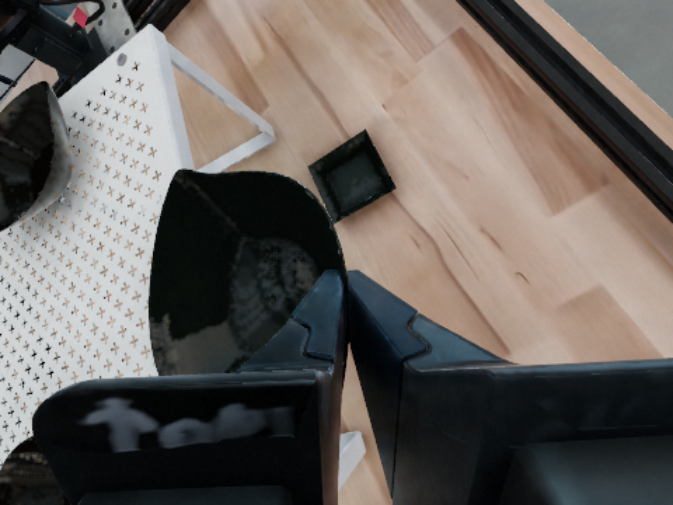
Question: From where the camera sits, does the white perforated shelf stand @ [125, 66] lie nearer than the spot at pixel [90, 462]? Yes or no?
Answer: No

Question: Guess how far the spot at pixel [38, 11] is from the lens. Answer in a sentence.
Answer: The z-distance from the camera to the spot at pixel [38, 11] is 0.365 m.

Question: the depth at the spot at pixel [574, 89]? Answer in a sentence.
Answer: The spot at pixel [574, 89] is at a depth of 0.249 m.

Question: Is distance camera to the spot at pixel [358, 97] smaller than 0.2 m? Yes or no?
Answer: No

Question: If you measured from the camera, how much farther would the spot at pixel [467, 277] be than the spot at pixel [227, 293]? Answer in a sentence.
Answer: Depth-wise, the spot at pixel [467, 277] exceeds the spot at pixel [227, 293] by 0.134 m.

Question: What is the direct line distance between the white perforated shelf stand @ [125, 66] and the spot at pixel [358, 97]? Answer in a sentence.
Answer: The white perforated shelf stand @ [125, 66] and the spot at pixel [358, 97] are 0.193 m apart.

